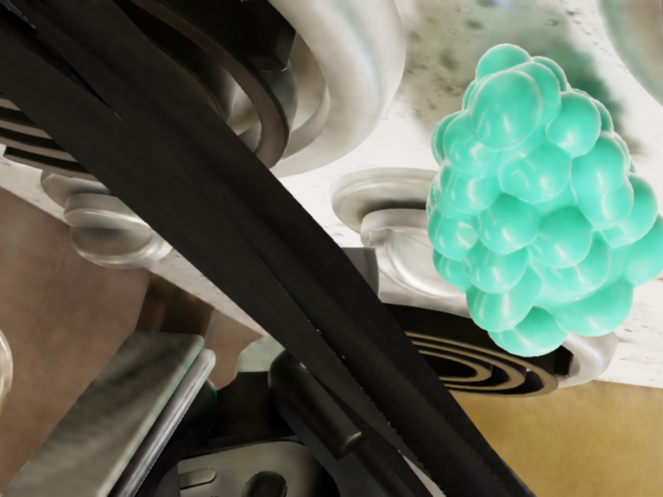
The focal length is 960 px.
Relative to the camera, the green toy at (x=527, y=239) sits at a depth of 14.8 cm.
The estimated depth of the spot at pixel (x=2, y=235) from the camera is 30.8 cm.
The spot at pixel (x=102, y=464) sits 9.4 cm from the camera.
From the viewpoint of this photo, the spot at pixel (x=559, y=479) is 38.0 cm away.
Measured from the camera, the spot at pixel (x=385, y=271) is 22.8 cm away.
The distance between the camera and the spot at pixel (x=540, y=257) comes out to 15.2 cm.
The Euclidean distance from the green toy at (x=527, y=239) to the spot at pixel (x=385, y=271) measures 8.2 cm.
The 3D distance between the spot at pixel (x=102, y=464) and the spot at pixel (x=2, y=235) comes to 23.1 cm.
